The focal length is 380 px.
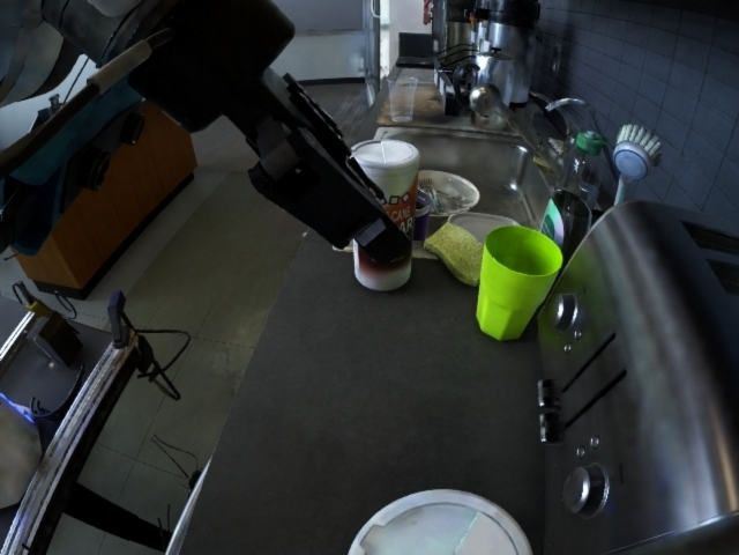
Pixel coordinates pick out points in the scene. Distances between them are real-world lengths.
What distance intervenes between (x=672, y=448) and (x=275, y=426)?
1.095ft

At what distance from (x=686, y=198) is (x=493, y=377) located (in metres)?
0.432

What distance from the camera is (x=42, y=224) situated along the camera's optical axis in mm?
118

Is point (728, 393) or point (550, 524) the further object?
point (550, 524)

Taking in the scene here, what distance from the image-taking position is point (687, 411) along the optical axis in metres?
0.144

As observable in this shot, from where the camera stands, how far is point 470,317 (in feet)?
1.485

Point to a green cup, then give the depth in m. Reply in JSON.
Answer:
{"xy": [513, 287], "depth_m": 0.356}

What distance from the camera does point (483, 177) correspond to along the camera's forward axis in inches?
38.04

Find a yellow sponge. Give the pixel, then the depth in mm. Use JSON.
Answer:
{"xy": [462, 243], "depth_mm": 533}

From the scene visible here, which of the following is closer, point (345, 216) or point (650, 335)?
point (345, 216)

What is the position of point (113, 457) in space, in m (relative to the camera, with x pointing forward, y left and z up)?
(1.060, 0.953, -0.669)

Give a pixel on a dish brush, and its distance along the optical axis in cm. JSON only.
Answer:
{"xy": [637, 147], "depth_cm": 30.8}

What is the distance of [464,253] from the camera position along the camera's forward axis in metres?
0.517

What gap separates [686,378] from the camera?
0.155 meters

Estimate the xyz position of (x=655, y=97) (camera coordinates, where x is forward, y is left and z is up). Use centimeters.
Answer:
(48.9, -52.1, 32.7)

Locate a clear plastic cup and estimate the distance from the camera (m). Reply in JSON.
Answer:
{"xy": [401, 112], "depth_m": 0.961}

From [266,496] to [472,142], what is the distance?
0.903m

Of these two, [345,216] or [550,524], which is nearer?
[345,216]

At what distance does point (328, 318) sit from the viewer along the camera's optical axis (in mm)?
455

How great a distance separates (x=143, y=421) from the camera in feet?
3.903

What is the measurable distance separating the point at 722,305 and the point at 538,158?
701mm
